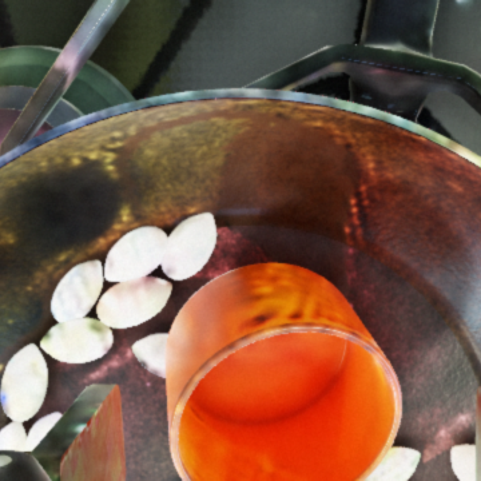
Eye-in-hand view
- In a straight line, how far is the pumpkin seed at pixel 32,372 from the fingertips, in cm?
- About 8.4 cm
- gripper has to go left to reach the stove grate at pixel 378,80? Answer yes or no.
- No
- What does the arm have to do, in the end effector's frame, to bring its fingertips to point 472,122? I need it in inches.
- 2.4 in to the right, then 2.7 in up, then 4.2 in forward
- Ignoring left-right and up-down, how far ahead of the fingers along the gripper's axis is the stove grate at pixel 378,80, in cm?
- About 6.3 cm
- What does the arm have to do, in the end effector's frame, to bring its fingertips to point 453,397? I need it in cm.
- 4.3 cm to the right, then 1.1 cm down, then 4.8 cm forward
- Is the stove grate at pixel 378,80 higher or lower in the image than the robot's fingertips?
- Higher
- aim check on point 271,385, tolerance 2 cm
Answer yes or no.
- Yes
